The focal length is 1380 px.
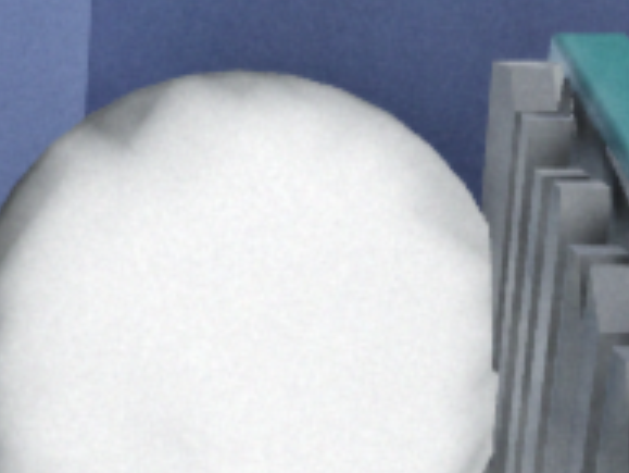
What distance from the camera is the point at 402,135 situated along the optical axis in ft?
0.25

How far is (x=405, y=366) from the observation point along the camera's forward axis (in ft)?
0.24

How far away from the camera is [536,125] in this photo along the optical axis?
64 millimetres

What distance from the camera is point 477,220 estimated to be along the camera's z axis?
76 mm

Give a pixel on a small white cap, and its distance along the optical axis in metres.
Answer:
(327,288), 0.074 metres

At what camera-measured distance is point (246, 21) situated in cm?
11.5

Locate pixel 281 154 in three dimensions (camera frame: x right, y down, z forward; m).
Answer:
(-0.002, -0.004, 0.076)

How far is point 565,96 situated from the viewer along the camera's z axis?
2.71 inches

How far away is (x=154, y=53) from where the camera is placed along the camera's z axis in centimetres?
11.4

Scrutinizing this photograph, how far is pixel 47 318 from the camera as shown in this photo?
7.4 centimetres

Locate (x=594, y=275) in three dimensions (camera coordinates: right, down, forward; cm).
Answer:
(1.0, 0.1, 5.0)
